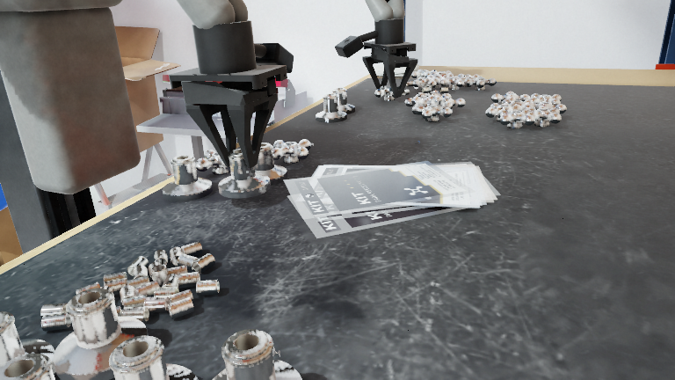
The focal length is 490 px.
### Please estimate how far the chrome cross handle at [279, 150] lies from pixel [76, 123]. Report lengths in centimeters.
36

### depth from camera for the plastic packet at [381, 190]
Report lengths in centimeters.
52

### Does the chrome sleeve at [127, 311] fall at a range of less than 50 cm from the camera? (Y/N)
Y

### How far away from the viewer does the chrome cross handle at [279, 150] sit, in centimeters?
64

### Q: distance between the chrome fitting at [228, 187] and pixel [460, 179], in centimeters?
26

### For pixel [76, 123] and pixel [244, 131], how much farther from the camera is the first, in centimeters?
29

